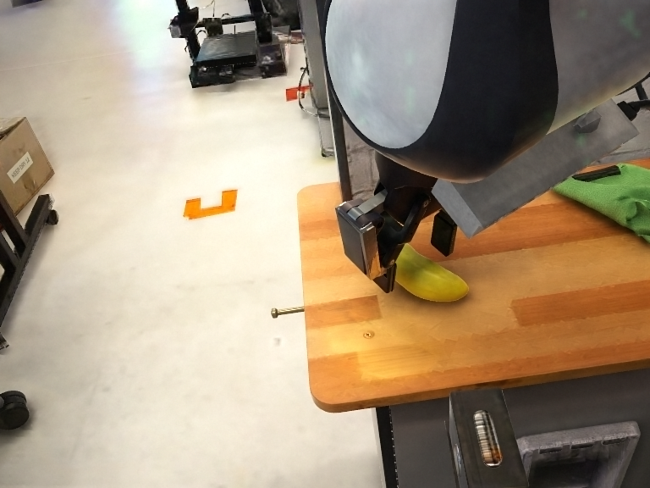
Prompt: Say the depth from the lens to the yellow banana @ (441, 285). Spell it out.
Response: Forty-eight centimetres

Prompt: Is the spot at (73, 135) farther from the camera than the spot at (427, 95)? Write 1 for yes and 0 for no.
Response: 1

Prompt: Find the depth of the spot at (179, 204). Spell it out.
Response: One hundred seventy-two centimetres

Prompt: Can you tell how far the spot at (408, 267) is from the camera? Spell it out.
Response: Fifty centimetres

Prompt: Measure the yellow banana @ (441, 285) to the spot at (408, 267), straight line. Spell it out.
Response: Three centimetres

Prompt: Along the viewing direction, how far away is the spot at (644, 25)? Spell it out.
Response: Twenty centimetres

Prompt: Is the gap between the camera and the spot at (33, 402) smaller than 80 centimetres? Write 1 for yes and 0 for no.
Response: 0

